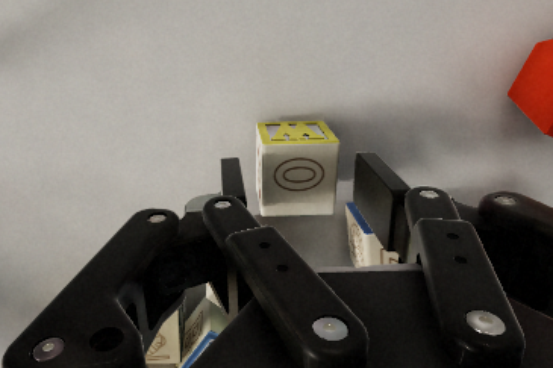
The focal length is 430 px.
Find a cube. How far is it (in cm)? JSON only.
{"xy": [309, 170], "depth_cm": 16.6}
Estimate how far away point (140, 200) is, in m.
0.204
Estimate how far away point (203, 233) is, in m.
0.119
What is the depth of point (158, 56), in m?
0.181
